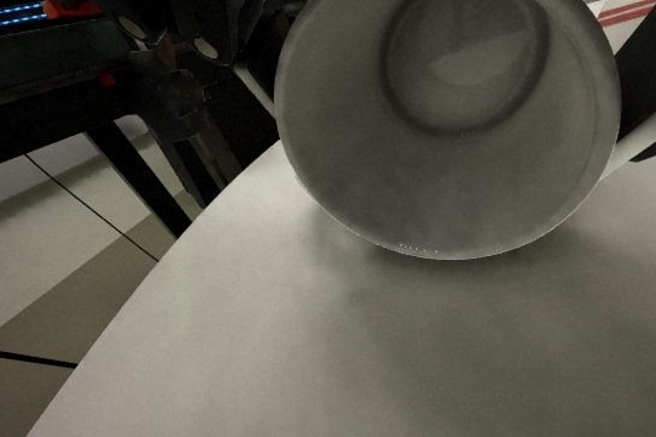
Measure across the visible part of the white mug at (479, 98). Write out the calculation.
Real size ≈ 7.5 cm
Edges: (274, 98), (621, 98)
Size in pixels = 621 - 274 = 347 px
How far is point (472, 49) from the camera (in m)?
0.122
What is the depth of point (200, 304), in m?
0.110
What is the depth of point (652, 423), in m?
0.053
